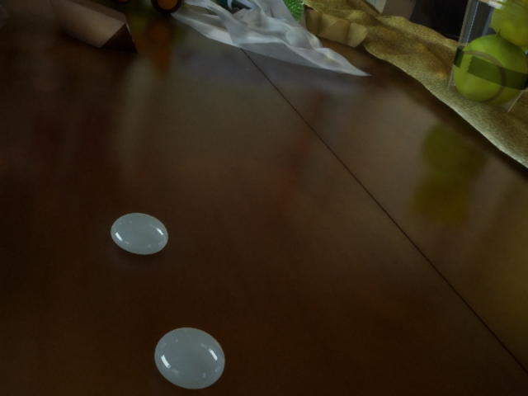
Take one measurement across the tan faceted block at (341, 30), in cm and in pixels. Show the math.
True size ≈ 7.1 cm
Endpoints: (305, 20), (364, 37)
Apparent size = √((364 − 305)² + (37 − 20)²) = 61 px
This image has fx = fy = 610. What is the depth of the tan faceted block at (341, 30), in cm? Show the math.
Distance from the camera = focal length × true size / apparent size = 610 × 7.1 / 61 = 71.0 cm
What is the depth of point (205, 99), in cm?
37.3
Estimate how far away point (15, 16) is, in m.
0.413
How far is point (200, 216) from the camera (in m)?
0.240
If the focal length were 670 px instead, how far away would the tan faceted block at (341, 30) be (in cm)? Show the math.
Distance from the camera = focal length × true size / apparent size = 670 × 7.1 / 61 = 78.0 cm
